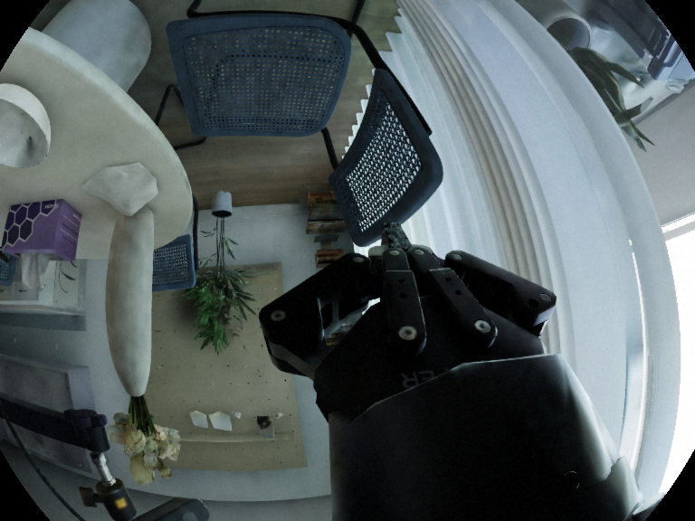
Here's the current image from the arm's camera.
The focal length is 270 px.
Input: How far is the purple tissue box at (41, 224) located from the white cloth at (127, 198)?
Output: 28.2 centimetres
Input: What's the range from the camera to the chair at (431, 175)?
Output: 40.5 centimetres
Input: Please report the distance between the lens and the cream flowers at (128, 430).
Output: 35.7 centimetres
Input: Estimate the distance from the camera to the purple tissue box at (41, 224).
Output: 34.5 centimetres
